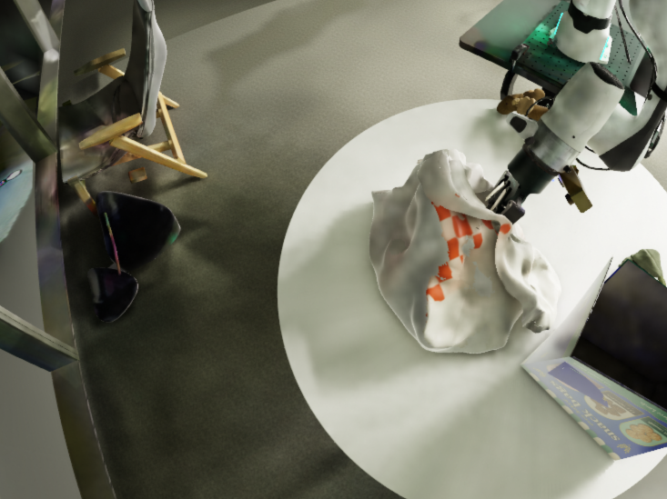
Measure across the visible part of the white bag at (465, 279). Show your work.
Physical span ≈ 31.1 cm
Edge pixels: (399, 186), (507, 338)
Apparent span = √((507 - 399)² + (338 - 186)²) = 186 px
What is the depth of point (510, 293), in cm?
64.7
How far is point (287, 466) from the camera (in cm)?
154.8
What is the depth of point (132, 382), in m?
1.746
